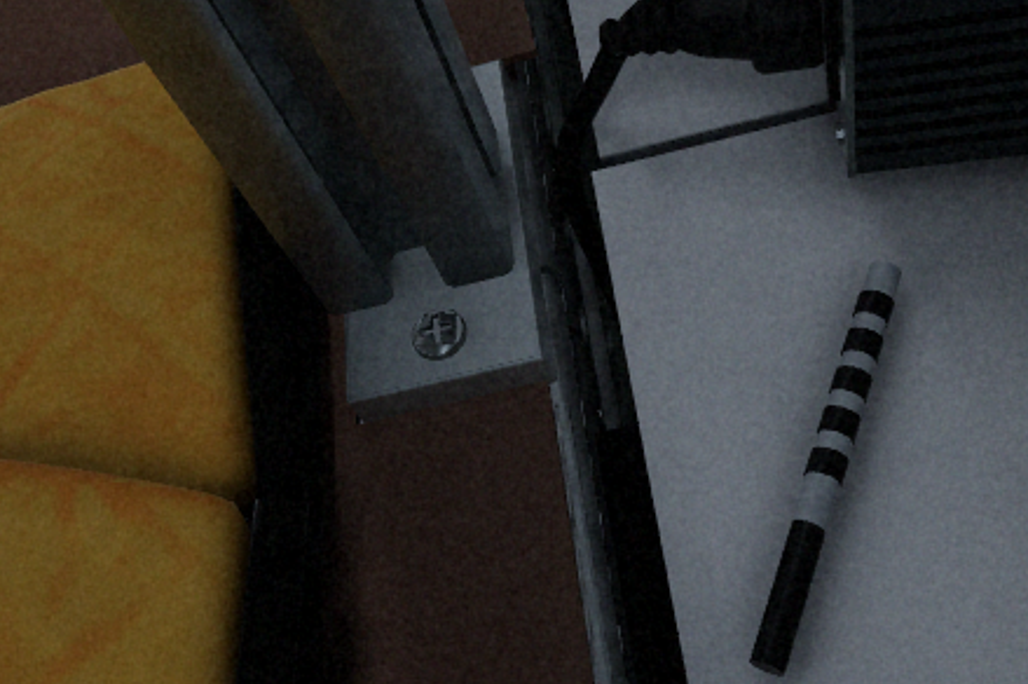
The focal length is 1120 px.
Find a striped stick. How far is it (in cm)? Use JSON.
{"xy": [769, 647], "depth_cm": 17.9}
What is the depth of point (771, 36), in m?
0.218
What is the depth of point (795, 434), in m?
0.204
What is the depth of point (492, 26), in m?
0.264
